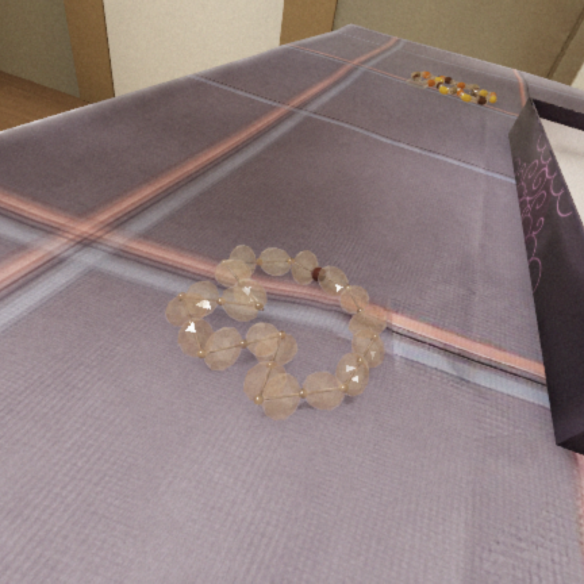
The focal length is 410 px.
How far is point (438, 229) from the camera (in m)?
0.197
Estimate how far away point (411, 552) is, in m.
0.087
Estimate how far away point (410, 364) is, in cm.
12.7
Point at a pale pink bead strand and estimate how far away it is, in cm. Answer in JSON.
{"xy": [367, 333], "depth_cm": 11.8}
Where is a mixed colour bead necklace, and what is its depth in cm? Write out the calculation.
Location: (434, 81)
Opposite edges: (412, 77), (495, 99)
Apparent size = sqrt((495 - 412)^2 + (99 - 77)^2) = 86 px
Actual size ≈ 8.7 cm
Distance from the camera = focal length * actual size / apparent size = 410 * 8.7 / 86 = 41.5 cm
